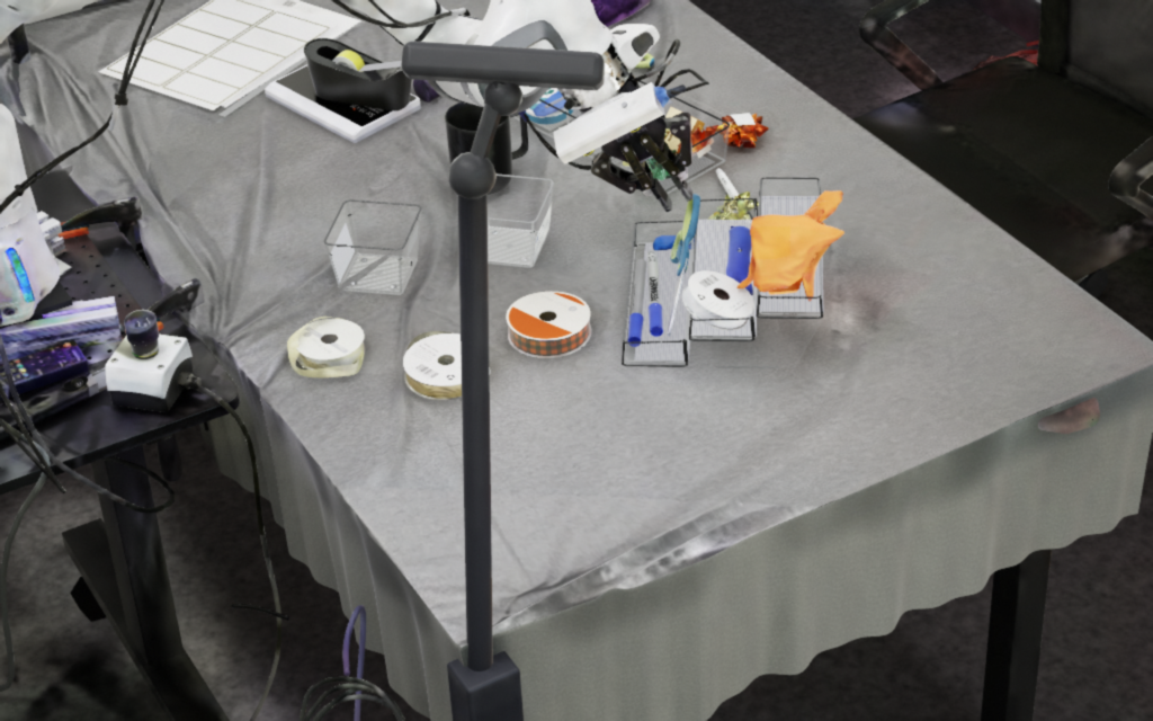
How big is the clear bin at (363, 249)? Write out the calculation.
Actual span ≈ 11.7 cm
Opposite edges: (367, 292), (375, 201)
Span in pixels = √((375 - 367)² + (292 - 201)²) = 91 px
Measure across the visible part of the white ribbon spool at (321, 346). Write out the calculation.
Actual span ≈ 9.0 cm
Opposite edges: (287, 346), (364, 346)
Span in pixels = 364 - 287 = 77 px
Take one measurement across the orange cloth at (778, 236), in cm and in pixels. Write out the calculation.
Actual span ≈ 9.2 cm
Opposite edges: (750, 230), (827, 248)
Span in pixels = √((827 - 750)² + (248 - 230)²) = 79 px
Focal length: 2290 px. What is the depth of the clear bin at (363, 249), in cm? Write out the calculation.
Depth = focal length · actual span / span in pixels = 2290 · 11.7 / 91 = 294.4 cm
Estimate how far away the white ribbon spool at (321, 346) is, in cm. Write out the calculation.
Depth = focal length · actual span / span in pixels = 2290 · 9.0 / 77 = 267.7 cm
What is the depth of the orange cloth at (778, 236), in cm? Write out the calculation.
Depth = focal length · actual span / span in pixels = 2290 · 9.2 / 79 = 266.7 cm
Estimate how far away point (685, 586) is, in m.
2.388
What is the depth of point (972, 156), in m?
3.473
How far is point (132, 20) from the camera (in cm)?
338.4
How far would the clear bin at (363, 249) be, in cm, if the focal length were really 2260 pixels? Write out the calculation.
Depth = focal length · actual span / span in pixels = 2260 · 11.7 / 91 = 290.6 cm
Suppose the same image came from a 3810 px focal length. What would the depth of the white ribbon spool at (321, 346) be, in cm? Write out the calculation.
Depth = focal length · actual span / span in pixels = 3810 · 9.0 / 77 = 445.3 cm
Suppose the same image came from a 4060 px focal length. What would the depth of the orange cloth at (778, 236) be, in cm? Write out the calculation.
Depth = focal length · actual span / span in pixels = 4060 · 9.2 / 79 = 472.8 cm
